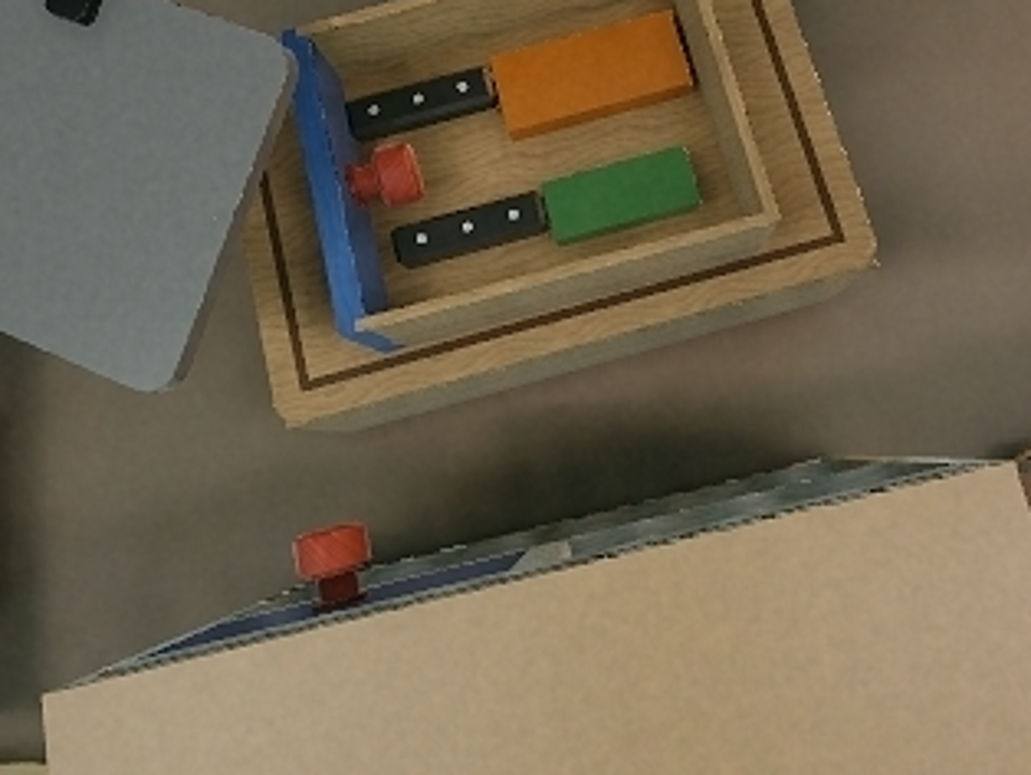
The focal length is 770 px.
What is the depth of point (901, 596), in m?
0.278
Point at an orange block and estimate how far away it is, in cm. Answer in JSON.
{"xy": [520, 77], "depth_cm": 41.8}
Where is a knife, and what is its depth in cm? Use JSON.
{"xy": [458, 238], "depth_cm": 40.3}
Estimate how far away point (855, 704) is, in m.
0.272
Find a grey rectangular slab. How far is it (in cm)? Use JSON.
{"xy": [132, 188], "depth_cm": 33.7}
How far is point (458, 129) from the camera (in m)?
0.432
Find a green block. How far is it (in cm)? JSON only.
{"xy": [625, 208], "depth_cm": 40.1}
